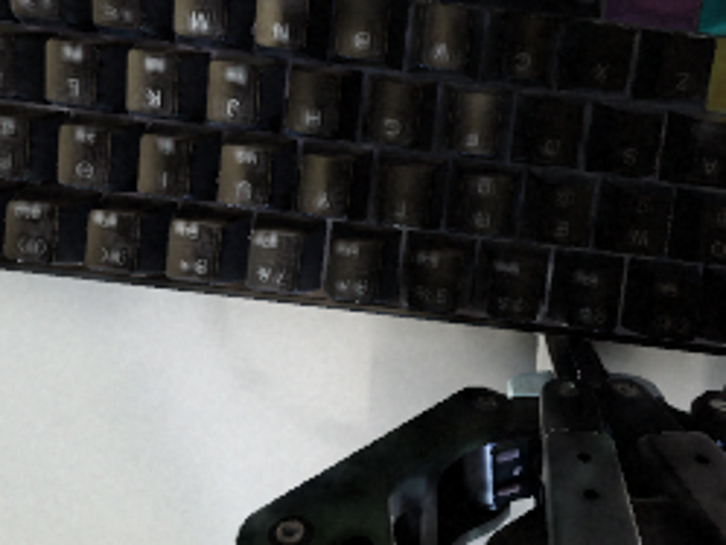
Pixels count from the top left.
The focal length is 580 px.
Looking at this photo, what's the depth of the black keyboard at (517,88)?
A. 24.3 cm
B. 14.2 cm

B.

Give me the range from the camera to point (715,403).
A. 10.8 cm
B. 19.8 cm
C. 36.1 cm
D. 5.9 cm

A.

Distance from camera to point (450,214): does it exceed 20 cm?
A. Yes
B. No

B.

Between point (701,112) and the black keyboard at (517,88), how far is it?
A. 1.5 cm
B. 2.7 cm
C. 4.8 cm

C.

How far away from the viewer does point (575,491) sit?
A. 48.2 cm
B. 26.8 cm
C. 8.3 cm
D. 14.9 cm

C.

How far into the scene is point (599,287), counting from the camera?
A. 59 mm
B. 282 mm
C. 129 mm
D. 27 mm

C.

